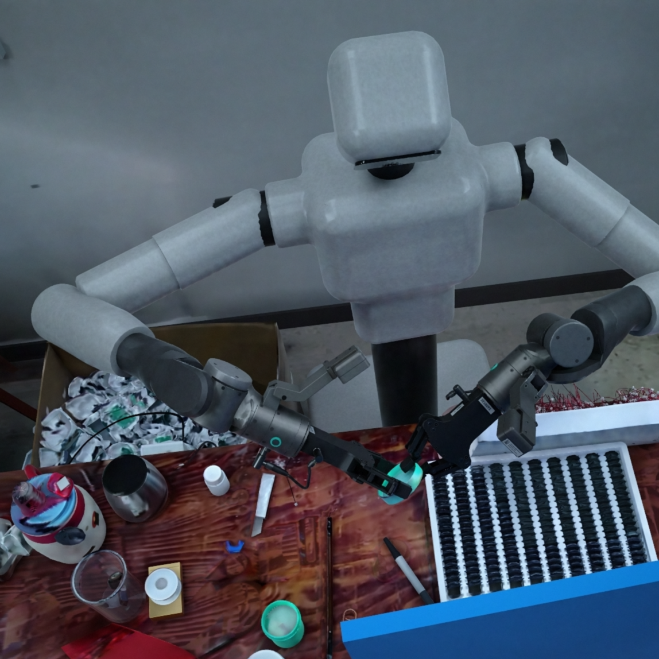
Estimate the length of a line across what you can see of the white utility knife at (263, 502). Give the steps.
Real size ≈ 11.4 cm
Endpoints: (258, 533), (269, 473)
Size in pixels = √((269 - 258)² + (533 - 473)²) = 61 px
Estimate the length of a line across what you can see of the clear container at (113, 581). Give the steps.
Real size ≈ 8.0 cm
Endpoints: (89, 606), (127, 568)
Size in pixels = √((127 - 89)² + (606 - 568)²) = 54 px
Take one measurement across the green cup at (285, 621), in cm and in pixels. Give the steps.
Real size ≈ 6.3 cm
Endpoints: (269, 638), (298, 609)
Size in pixels = √((298 - 269)² + (638 - 609)²) = 41 px
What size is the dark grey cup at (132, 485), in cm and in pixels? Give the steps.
Real size ≈ 12.6 cm
Endpoints: (114, 459), (154, 516)
Size in pixels = √((154 - 114)² + (516 - 459)²) = 70 px
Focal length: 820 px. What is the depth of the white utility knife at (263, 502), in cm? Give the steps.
Distance from the camera = focal length · real size / size in pixels = 820 · 11.4 / 61 = 153.2 cm
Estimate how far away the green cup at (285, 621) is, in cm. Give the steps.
Distance from the camera = focal length · real size / size in pixels = 820 · 6.3 / 41 = 126.0 cm
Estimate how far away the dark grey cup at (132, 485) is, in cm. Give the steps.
Distance from the camera = focal length · real size / size in pixels = 820 · 12.6 / 70 = 147.6 cm
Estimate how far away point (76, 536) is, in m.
1.332
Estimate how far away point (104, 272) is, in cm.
117.4
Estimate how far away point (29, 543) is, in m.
1.378
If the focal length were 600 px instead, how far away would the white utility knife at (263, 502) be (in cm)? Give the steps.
Distance from the camera = focal length · real size / size in pixels = 600 · 11.4 / 61 = 112.1 cm
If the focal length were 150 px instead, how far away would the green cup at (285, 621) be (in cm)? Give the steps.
Distance from the camera = focal length · real size / size in pixels = 150 · 6.3 / 41 = 23.0 cm
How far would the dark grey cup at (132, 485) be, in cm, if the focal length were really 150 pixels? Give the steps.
Distance from the camera = focal length · real size / size in pixels = 150 · 12.6 / 70 = 27.0 cm
